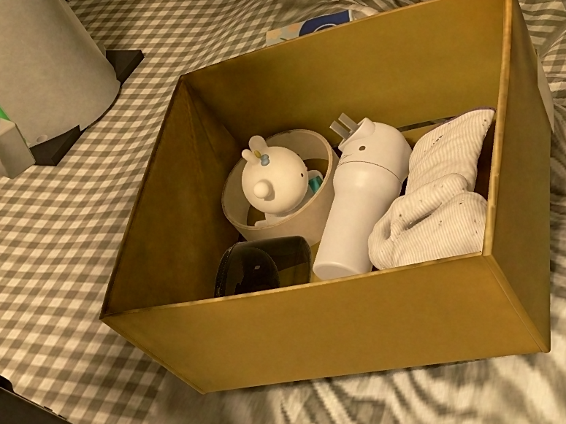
**Question:** depth from camera for the surface at (354, 372)
(in mm) Leave out the unit.
**Answer:** 544

**Question:** Compute the depth of the surface at (105, 257) in camera coordinates. (in mm) Leave out the unit.
**Answer:** 764

**Question:** Checking: how far is the surface at (354, 372) from the surface at (0, 55)? (in mm) Leave out the unit.
**Answer:** 509

**Question:** Tell me how far it is between the surface at (547, 135) and the surface at (224, 67). (in mm) Leave out the unit.
**Answer:** 209

**Question:** Is it the surface at (0, 55) or the surface at (224, 67) that's closer to the camera?
**Answer:** surface at (224, 67)

**Question:** nearer the camera? the surface at (307, 408) or the surface at (359, 14)
**Answer:** surface at (307, 408)

**Question:** What distance is the surface at (547, 135) from the camera at? (in mm) Leave out the unit.
**Answer:** 568

